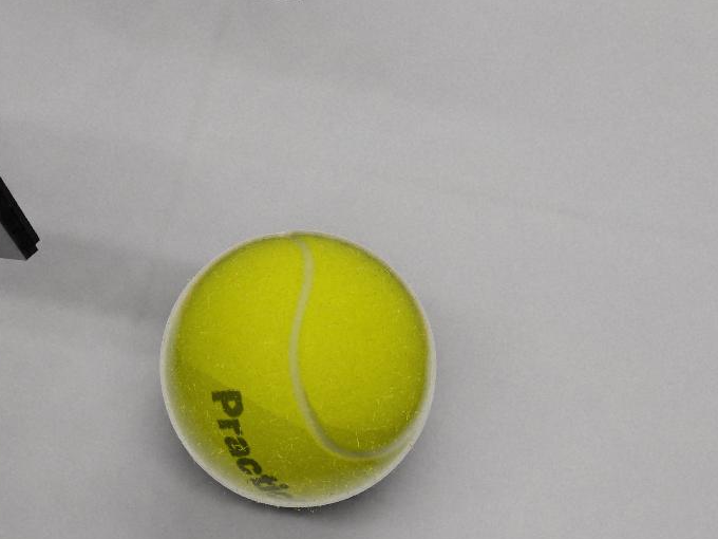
Seen from the camera, the surface at column 619, row 37 lies at a depth of 46 in.
Seen from the camera, the surface at column 189, row 267 lies at a depth of 44 in.
Seen from the camera, the surface at column 577, row 440 lies at a depth of 43 in.
Seen from the camera, the surface at column 48, row 53 lies at a depth of 46 in.
Seen from the camera, the surface at column 668, row 538 lies at a depth of 43 in.
Seen from the camera, the surface at column 136, row 263 lies at a depth of 44 in.
The surface at column 329, row 101 is at a depth of 46 in.
The segment joining the surface at column 619, row 37 and the surface at column 136, row 263 has a length of 6 in.
